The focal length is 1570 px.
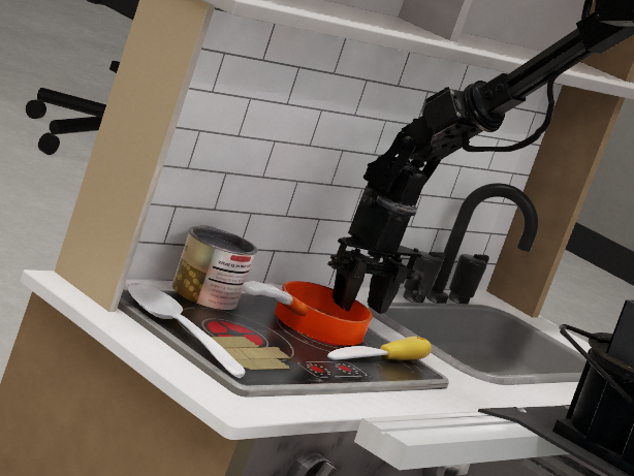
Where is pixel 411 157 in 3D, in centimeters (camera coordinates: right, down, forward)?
(8.7, -7.4, 144.3)

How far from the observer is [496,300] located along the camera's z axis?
5.936 ft

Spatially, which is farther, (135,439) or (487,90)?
(487,90)

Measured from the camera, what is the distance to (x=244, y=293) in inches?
58.44

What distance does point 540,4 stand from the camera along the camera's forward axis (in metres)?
1.692

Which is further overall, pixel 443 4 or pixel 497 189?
pixel 497 189

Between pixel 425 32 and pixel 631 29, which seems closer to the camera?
pixel 631 29

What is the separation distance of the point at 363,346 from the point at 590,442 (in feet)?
0.845

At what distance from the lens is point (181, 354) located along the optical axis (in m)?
1.288

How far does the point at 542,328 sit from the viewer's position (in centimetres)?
176.0

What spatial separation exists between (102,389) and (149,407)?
5.9 cm

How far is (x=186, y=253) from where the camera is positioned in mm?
1411

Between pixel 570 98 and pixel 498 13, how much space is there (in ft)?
0.567

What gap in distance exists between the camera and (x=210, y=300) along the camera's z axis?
4.611 feet

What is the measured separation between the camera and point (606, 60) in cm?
174.1

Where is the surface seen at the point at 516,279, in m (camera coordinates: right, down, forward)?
(0.230, 0.048, 1.808)

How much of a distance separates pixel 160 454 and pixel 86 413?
97mm
